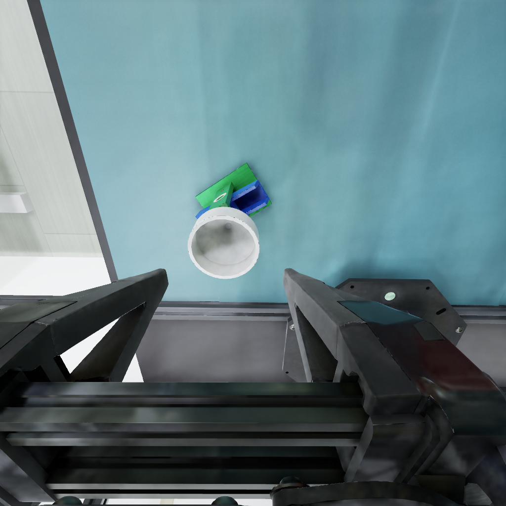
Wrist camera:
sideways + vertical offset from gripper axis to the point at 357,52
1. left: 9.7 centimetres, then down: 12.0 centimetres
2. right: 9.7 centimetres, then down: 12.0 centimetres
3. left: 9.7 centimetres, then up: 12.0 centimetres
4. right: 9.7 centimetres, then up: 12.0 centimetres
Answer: 4
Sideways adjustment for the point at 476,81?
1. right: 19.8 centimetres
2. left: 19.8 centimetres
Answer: 1
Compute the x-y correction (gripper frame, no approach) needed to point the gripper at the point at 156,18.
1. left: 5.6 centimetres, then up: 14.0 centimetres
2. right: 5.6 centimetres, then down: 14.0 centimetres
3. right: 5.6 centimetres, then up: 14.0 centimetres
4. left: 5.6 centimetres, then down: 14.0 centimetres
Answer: 1
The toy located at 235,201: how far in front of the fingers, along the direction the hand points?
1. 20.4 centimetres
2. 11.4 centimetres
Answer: 2
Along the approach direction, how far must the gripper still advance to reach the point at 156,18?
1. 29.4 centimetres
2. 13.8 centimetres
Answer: 2
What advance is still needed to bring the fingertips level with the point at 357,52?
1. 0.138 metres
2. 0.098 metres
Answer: 1
